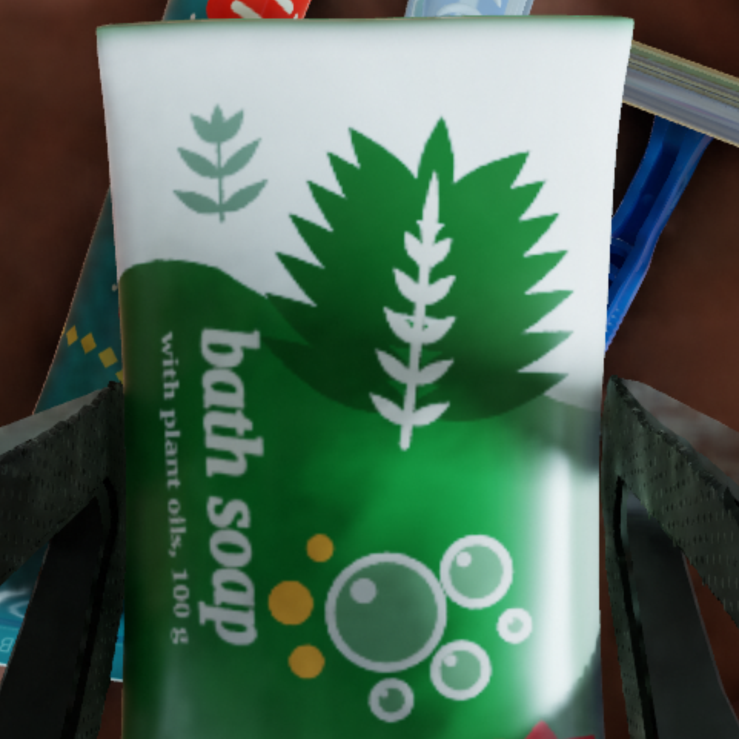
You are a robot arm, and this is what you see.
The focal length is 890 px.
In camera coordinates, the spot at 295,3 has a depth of 13.3 centimetres.
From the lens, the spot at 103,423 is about 9.1 centimetres away.
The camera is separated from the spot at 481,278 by 8.6 centimetres.
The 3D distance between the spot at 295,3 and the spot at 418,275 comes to 6.8 centimetres.
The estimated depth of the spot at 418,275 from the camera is 8.6 centimetres.
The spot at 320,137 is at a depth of 8.6 centimetres.
